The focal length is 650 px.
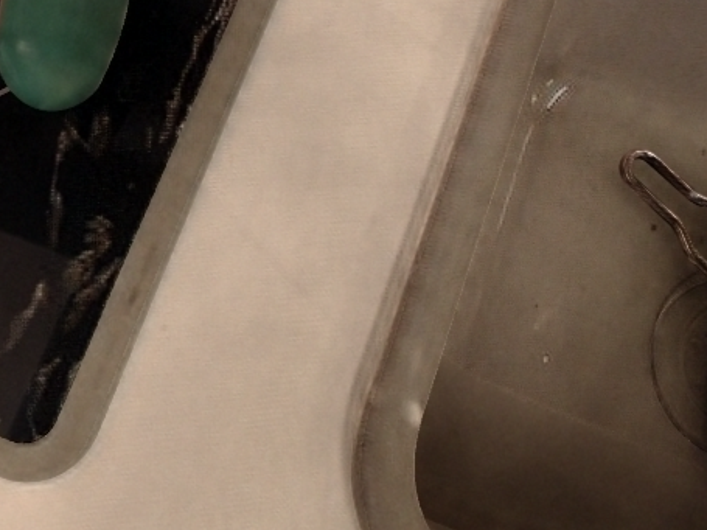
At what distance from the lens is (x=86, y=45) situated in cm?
12.1

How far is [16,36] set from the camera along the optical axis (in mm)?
115

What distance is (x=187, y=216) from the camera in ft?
0.467

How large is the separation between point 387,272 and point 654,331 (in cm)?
12.0

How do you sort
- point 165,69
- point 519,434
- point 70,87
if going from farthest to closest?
point 519,434 → point 165,69 → point 70,87

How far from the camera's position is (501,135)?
0.500 ft

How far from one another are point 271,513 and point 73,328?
56 millimetres

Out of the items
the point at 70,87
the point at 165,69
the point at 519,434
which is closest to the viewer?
the point at 70,87

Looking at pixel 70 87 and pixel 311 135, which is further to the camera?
pixel 311 135

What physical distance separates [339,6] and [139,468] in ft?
0.377

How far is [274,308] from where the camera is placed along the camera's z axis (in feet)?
0.470

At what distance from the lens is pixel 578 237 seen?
8.97 inches

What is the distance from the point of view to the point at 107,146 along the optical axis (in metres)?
0.138

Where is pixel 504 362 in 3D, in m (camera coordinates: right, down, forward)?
(0.047, 0.031, 0.217)

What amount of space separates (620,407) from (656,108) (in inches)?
4.03

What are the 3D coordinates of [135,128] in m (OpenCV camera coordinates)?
(-0.048, -0.030, 0.140)

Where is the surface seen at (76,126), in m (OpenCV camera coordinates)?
(-0.061, -0.031, 0.137)

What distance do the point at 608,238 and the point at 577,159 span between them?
0.029 metres

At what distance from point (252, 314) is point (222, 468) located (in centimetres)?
3.3

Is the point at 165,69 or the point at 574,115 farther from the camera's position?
the point at 574,115

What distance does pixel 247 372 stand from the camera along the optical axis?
0.140 meters

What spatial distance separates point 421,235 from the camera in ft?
0.488
